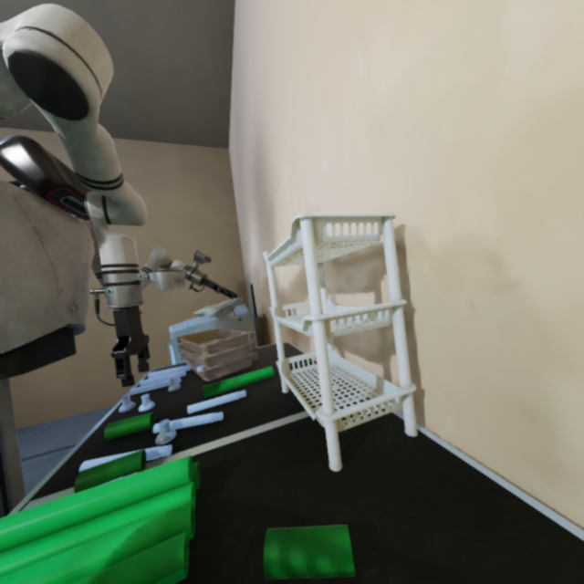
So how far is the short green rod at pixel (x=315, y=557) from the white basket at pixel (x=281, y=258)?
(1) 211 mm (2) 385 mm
2
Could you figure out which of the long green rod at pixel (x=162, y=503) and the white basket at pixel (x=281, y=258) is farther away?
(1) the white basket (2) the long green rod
1
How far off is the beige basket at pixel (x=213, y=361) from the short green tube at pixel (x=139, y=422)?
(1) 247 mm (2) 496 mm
1
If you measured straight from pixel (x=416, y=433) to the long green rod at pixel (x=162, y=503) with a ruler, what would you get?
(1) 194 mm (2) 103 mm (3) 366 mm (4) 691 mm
3
